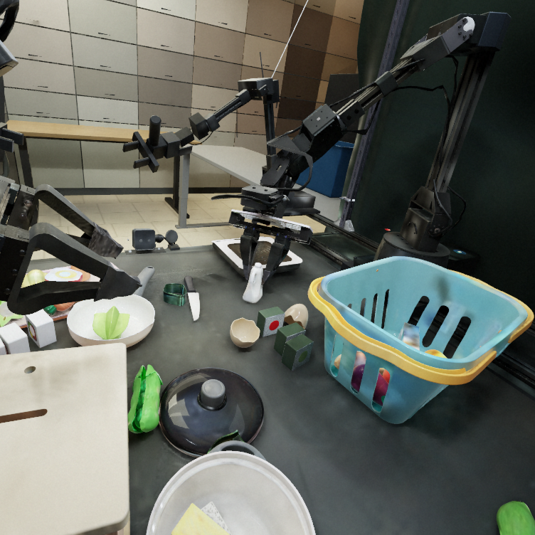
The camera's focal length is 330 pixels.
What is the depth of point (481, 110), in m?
0.703
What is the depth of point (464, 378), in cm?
29.5
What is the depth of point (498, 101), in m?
0.683
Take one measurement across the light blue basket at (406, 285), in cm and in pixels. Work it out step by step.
Physical size: about 25.4 cm
Edge pixels: (326, 370), (476, 278)
Size in the image = sqrt((476 - 326)^2 + (370 - 278)^2) = 176 px
